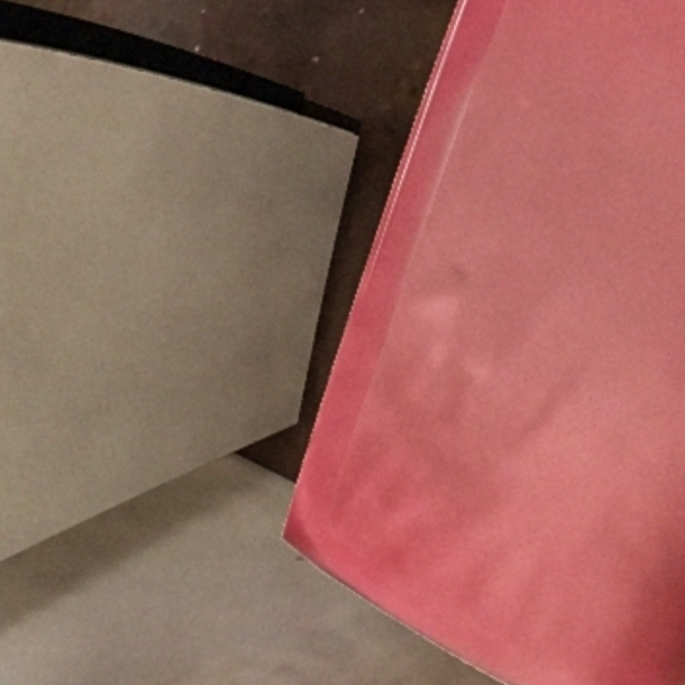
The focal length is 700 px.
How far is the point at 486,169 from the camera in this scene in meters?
0.25

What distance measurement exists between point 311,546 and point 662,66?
24.2cm

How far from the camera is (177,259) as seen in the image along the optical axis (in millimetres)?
812

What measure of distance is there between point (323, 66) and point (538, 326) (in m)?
1.06

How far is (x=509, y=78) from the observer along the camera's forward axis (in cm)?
24.0

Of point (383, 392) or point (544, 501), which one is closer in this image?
point (544, 501)

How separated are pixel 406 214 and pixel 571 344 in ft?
0.26

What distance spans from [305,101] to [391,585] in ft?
2.64

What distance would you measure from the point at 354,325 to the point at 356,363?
1.6 cm

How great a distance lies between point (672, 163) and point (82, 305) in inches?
23.90

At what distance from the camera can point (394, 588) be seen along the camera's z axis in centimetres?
28.4

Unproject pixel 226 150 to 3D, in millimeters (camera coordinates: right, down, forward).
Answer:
(-143, -237, 830)

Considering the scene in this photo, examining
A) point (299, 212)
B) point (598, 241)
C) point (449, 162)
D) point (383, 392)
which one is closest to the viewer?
point (598, 241)

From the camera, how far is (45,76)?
56.1cm

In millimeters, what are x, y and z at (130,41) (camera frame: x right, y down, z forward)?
(-211, -305, 637)

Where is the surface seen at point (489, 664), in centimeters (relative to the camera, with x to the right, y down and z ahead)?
(6.2, 13.6, 26.8)

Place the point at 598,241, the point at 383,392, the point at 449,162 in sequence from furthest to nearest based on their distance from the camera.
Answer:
1. the point at 383,392
2. the point at 449,162
3. the point at 598,241

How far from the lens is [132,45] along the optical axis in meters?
0.64

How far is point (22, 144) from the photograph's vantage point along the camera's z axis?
1.851ft

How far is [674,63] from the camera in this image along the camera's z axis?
213mm

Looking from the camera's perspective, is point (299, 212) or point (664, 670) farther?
point (299, 212)

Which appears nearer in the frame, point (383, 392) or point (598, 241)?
point (598, 241)

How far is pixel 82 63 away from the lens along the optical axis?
1.945 ft
